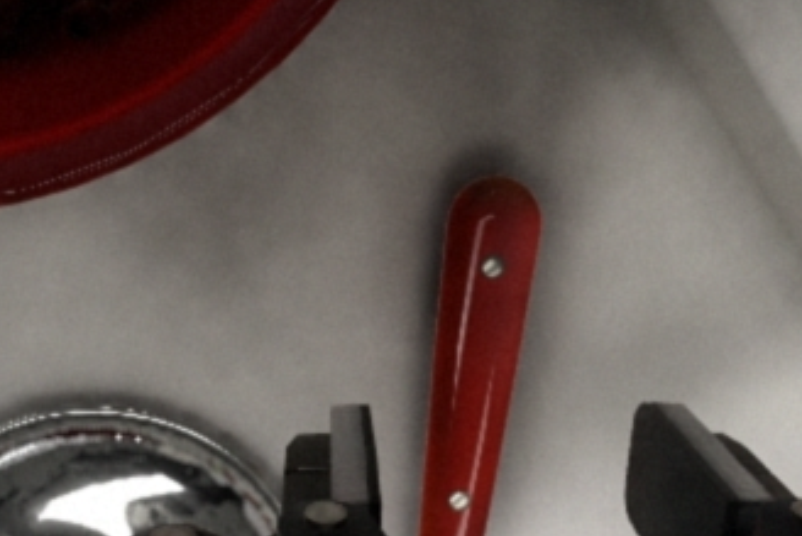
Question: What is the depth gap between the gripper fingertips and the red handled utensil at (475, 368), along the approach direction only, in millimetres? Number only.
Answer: 34

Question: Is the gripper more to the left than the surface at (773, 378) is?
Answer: yes

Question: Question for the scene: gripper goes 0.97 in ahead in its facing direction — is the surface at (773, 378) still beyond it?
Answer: yes

